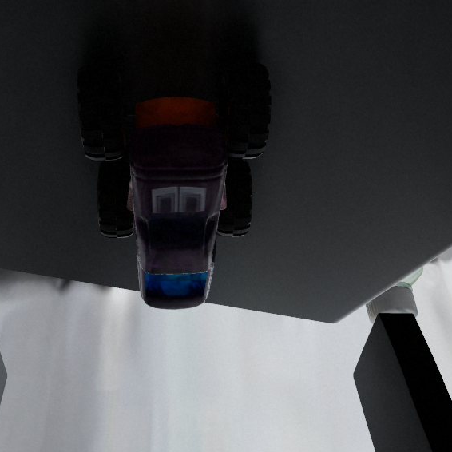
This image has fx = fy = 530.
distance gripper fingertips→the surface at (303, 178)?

approximately 104 mm

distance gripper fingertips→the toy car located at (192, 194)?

approximately 37 mm

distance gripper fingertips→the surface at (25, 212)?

approximately 119 mm

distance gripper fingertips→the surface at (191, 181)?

approximately 37 mm

